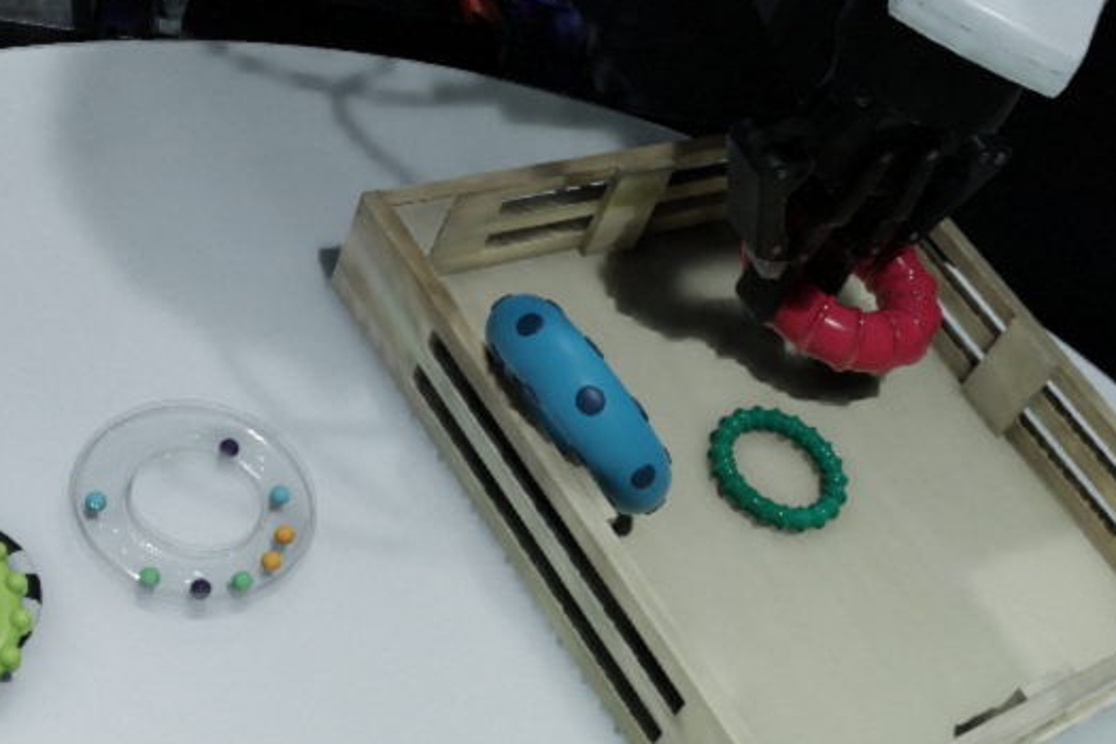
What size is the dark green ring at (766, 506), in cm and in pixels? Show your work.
Actual size ~ 6.2 cm
Edge pixels: (716, 428), (839, 510)
Apparent size = sqrt((839 - 716)**2 + (510 - 428)**2) = 148 px
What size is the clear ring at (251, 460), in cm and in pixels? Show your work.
Actual size ~ 8.2 cm
Edge pixels: (66, 505), (316, 505)
Apparent size = 316 - 66 = 250 px
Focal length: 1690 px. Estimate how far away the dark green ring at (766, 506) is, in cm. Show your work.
Distance = focal length * actual size / apparent size = 1690 * 6.2 / 148 = 70.8 cm
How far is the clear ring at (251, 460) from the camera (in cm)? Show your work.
Distance = focal length * actual size / apparent size = 1690 * 8.2 / 250 = 55.4 cm
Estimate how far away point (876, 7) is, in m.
0.61
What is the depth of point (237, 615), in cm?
57.7
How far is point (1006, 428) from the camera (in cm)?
79.0
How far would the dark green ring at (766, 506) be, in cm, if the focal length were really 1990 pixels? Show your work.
Distance = focal length * actual size / apparent size = 1990 * 6.2 / 148 = 83.4 cm
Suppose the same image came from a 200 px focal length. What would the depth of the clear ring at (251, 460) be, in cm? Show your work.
Distance = focal length * actual size / apparent size = 200 * 8.2 / 250 = 6.6 cm
